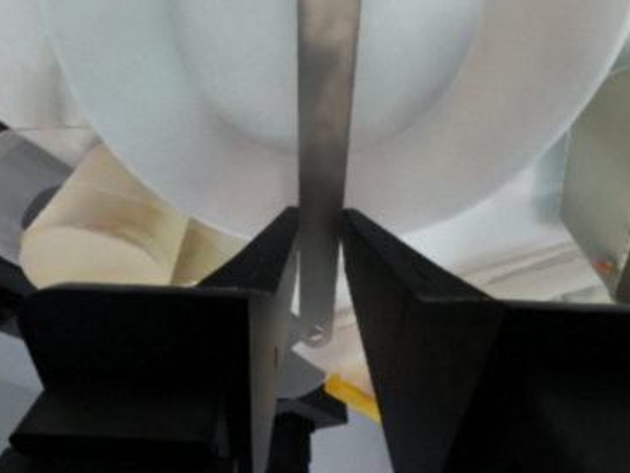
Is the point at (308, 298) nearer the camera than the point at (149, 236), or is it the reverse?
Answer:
The point at (308, 298) is nearer.
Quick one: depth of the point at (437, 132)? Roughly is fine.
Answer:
Around 13 centimeters.
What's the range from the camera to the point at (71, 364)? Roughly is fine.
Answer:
Around 4 centimeters.
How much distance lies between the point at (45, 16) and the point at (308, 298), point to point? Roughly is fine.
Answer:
About 11 centimeters, straight-line.
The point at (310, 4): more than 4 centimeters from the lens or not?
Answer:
Yes.
